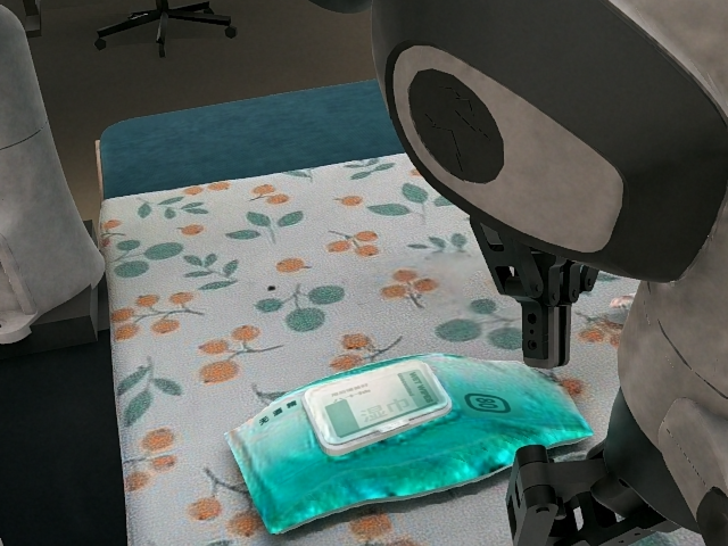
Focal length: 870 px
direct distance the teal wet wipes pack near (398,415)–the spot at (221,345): 7.9 inches
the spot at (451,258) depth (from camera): 30.9 inches
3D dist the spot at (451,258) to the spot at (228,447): 11.4 inches
